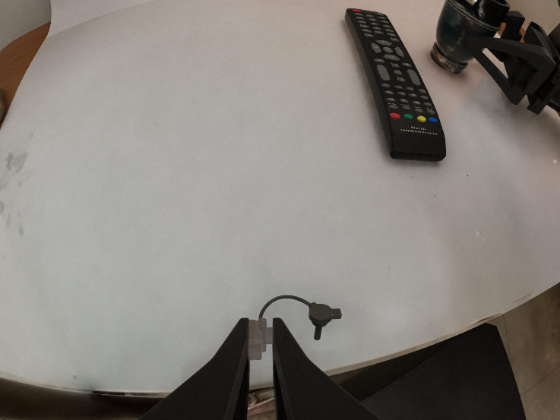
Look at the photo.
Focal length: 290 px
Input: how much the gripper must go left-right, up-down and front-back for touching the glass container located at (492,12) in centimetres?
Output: right by 20 centimeters, up by 19 centimeters and forward by 12 centimeters
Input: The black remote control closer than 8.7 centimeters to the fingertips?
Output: no
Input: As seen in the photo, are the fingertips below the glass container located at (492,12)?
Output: yes
